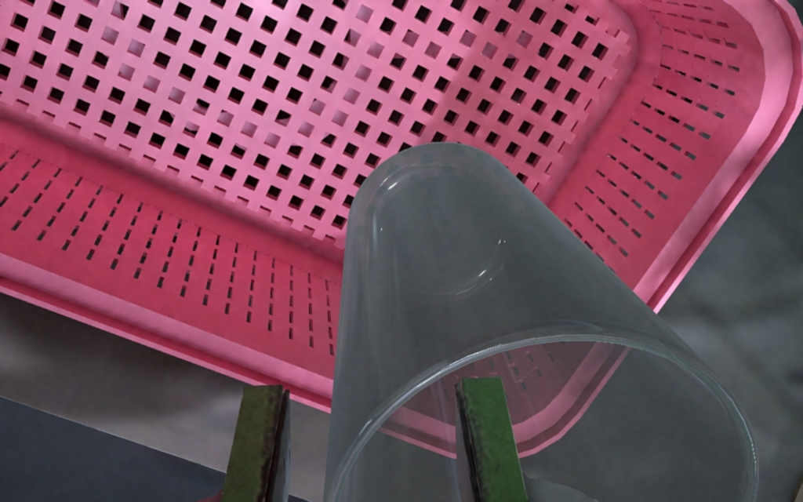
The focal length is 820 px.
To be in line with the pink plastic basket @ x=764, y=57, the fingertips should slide 9 cm to the right.
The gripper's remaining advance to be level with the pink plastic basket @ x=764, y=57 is 5 cm.
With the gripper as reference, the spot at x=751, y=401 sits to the right.
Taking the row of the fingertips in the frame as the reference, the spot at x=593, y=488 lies below it.
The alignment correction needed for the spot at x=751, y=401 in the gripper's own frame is 13 cm to the right and 7 cm down.
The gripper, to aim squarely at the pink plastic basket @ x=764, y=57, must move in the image up.
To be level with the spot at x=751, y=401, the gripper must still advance 11 cm.
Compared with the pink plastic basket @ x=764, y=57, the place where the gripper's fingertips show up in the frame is lower.
